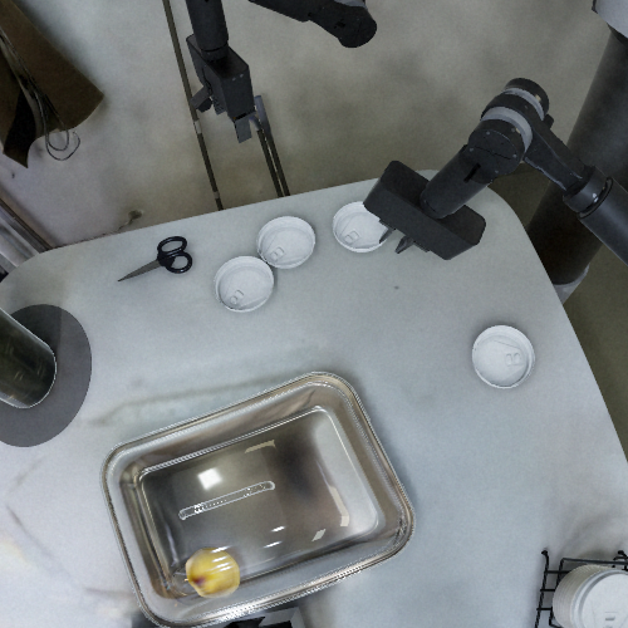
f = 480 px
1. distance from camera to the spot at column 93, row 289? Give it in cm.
74.6 cm.
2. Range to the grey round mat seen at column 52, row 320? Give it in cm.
72.2 cm.
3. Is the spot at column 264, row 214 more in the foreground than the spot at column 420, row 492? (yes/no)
No.
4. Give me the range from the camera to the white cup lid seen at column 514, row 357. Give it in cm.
64.7 cm.
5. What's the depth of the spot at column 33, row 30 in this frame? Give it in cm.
97.0 cm.
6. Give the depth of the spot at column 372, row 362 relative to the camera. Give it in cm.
66.6 cm.
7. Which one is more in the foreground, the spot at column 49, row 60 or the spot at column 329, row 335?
The spot at column 329, row 335.
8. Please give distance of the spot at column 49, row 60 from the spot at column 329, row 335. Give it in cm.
111.6 cm.
